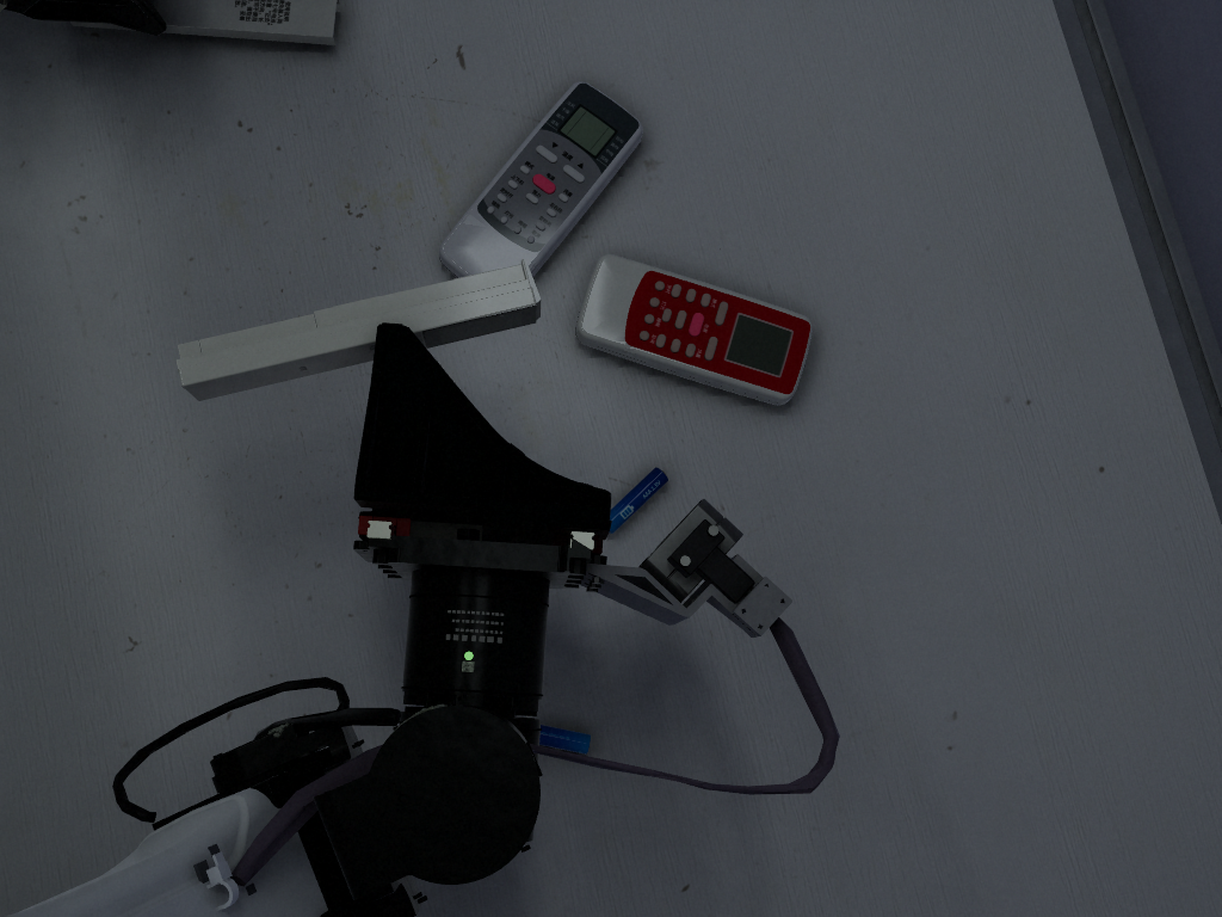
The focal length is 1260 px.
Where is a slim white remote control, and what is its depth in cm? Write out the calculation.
Position in the image: (245, 368)
Edges: (180, 377), (536, 289)
Span in pixels = √((536 - 180)² + (377 - 289)²) = 367 px
Physical span ≈ 15.1 cm
Distance from the camera = focal length · physical span / span in pixels = 1260 · 15.1 / 367 = 51.8 cm
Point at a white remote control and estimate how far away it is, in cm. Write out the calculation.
Position in the image: (648, 314)
Edges: (583, 295), (805, 364)
Span in pixels = √((805 - 583)² + (364 - 295)²) = 232 px
Physical span ≈ 12.8 cm
Distance from the camera = focal length · physical span / span in pixels = 1260 · 12.8 / 232 = 69.5 cm
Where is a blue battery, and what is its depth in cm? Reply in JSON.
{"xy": [641, 494], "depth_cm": 68.4}
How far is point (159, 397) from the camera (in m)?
0.686
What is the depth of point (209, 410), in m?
0.686
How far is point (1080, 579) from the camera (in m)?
0.702
